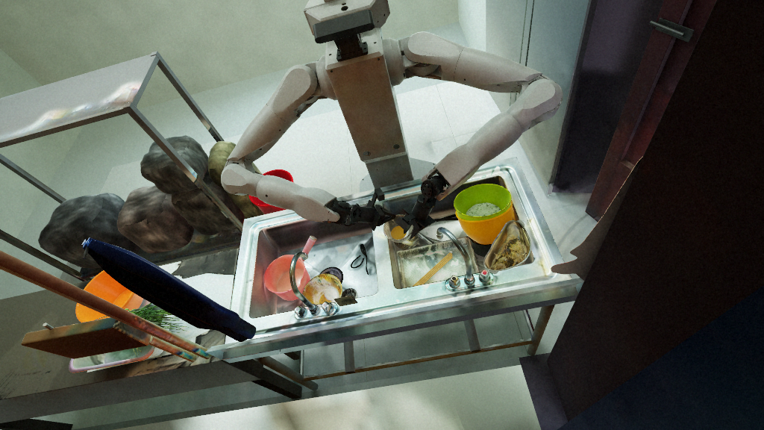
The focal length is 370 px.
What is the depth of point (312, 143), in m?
3.048
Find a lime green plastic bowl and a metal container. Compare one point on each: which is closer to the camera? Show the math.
Lime green plastic bowl: at (492, 200), depth ~ 149.3 cm
Metal container: at (516, 227), depth ~ 134.0 cm
Compare the depths: 134.0 < 149.3
Answer: metal container
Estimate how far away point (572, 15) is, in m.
1.519
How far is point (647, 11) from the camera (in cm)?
135.8
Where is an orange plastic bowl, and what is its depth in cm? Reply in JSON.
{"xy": [475, 228], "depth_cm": 135.9}
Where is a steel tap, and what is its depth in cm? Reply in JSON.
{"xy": [472, 283], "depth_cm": 121.6}
